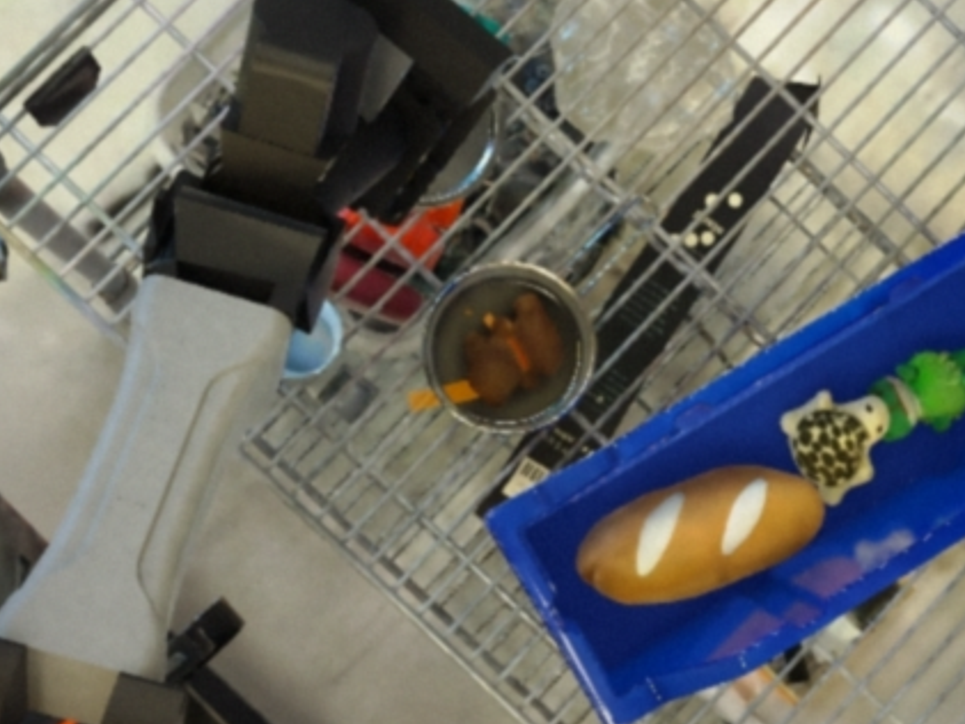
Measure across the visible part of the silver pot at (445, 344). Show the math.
Actual size ~ 7.9 cm
Edges: (529, 263), (585, 391)
Size in pixels = sqrt((585 - 529)**2 + (391 - 263)**2) = 140 px
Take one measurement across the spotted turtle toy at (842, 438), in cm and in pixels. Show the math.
Actual size ~ 6.2 cm
Edges: (797, 466), (888, 410)
Size in pixels = sqrt((888 - 797)**2 + (466 - 410)**2) = 107 px
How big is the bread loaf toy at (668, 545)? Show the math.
Actual size ~ 14.3 cm
Edges: (582, 578), (818, 490)
Size in pixels = sqrt((818 - 582)**2 + (578 - 490)**2) = 252 px
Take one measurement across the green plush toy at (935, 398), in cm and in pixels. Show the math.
Actual size ~ 4.5 cm
Edges: (907, 360), (952, 421)
Size in pixels = sqrt((952 - 907)**2 + (421 - 360)**2) = 76 px
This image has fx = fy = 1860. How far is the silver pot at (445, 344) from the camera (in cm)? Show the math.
Distance = focal length * actual size / size in pixels = 1860 * 7.9 / 140 = 105.0 cm
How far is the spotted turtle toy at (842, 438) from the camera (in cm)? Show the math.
Distance = focal length * actual size / size in pixels = 1860 * 6.2 / 107 = 107.8 cm
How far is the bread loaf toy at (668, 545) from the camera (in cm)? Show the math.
Distance = focal length * actual size / size in pixels = 1860 * 14.3 / 252 = 105.5 cm
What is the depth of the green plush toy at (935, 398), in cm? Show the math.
Distance = focal length * actual size / size in pixels = 1860 * 4.5 / 76 = 110.1 cm
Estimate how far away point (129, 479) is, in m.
0.729
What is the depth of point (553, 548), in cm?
107.0
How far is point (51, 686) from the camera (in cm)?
70.5
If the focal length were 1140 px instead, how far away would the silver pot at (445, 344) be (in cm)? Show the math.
Distance = focal length * actual size / size in pixels = 1140 * 7.9 / 140 = 64.3 cm
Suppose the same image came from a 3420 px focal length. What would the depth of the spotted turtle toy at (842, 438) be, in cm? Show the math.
Distance = focal length * actual size / size in pixels = 3420 * 6.2 / 107 = 198.2 cm
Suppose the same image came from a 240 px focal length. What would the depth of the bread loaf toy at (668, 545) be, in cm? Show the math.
Distance = focal length * actual size / size in pixels = 240 * 14.3 / 252 = 13.6 cm
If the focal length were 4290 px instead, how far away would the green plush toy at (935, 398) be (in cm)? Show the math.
Distance = focal length * actual size / size in pixels = 4290 * 4.5 / 76 = 254.0 cm
